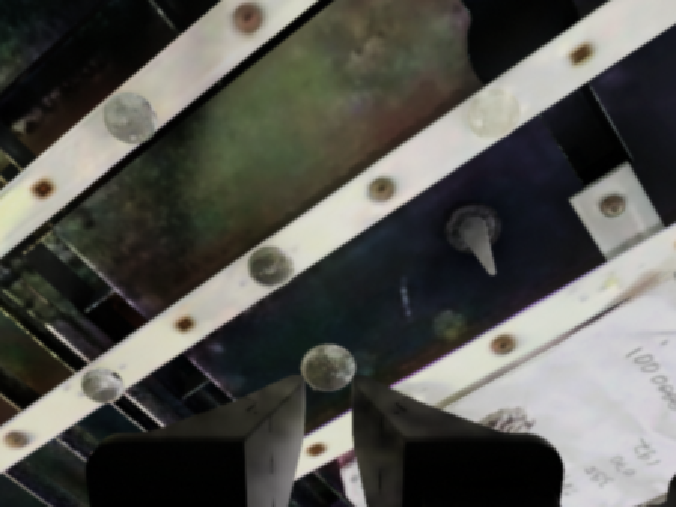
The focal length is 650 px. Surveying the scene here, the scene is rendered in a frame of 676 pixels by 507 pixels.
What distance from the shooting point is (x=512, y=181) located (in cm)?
21.1

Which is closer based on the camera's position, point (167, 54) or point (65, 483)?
point (167, 54)

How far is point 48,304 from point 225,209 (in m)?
0.074

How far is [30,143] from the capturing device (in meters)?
0.217

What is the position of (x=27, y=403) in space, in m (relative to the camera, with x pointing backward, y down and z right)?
(-0.255, 0.059, -0.121)

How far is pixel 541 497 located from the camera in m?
0.116

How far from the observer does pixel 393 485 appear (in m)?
0.127

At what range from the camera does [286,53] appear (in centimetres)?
19.1

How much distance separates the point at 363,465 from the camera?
163mm

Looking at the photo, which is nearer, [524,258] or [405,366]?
[524,258]

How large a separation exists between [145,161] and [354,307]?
87mm

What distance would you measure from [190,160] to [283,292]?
0.186ft

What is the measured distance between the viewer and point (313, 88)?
0.196m

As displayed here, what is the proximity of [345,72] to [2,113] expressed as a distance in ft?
0.373

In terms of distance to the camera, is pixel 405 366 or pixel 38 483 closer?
pixel 405 366

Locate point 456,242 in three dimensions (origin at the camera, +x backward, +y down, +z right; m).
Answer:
(-0.219, -0.004, 0.040)

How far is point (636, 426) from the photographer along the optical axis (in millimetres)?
253
